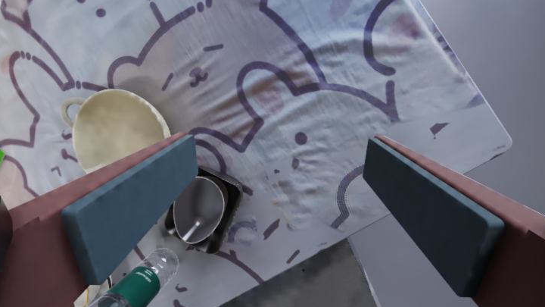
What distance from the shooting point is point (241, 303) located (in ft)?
2.724

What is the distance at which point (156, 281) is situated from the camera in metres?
0.369

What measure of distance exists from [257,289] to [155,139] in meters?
0.694

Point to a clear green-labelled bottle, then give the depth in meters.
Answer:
[120,295], 0.321 meters

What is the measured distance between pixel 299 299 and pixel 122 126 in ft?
2.569

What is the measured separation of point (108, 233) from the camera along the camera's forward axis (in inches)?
1.99

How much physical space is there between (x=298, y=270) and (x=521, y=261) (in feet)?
2.723

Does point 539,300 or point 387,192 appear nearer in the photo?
point 539,300

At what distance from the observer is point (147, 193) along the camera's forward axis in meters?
0.065

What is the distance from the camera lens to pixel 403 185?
67mm

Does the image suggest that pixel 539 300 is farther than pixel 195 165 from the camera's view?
No

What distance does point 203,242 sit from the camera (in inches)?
14.73

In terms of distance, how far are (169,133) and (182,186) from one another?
295mm

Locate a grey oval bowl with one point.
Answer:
[207, 212]

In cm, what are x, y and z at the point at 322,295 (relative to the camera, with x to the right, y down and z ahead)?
(17.6, 49.9, 76.4)

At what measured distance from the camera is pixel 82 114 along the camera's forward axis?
360mm

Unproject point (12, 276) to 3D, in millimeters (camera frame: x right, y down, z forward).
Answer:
(-41, 19, 35)

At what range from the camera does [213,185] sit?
383mm

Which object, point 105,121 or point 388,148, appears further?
point 105,121
